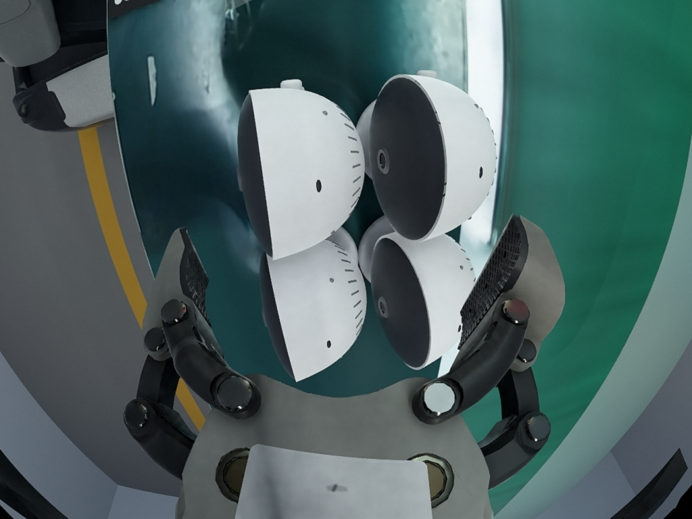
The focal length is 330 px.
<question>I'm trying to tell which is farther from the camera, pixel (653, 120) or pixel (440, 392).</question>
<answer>Pixel (653, 120), I'd say.</answer>
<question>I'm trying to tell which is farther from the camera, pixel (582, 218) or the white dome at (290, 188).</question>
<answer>Pixel (582, 218), I'd say.</answer>
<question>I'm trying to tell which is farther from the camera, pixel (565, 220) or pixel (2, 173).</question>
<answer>Pixel (2, 173), I'd say.</answer>
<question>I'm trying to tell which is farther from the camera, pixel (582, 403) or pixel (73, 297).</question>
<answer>Pixel (73, 297), I'd say.</answer>
